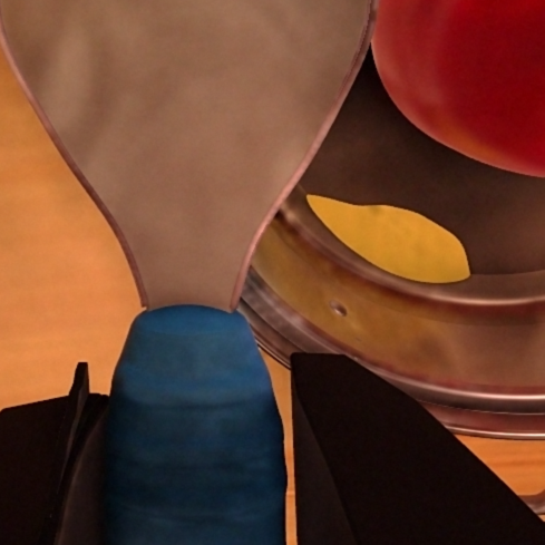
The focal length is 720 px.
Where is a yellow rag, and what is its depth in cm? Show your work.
Location: (418, 243)
Endpoints: (315, 213), (467, 264)
Size in pixels = √((467 − 315)² + (264 − 213)²) = 160 px
True size ≈ 2.6 cm
Depth = focal length × true size / size in pixels = 720 × 2.6 / 160 = 11.7 cm
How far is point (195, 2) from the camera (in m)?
0.064
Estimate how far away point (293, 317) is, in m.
0.100
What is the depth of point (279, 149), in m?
0.067
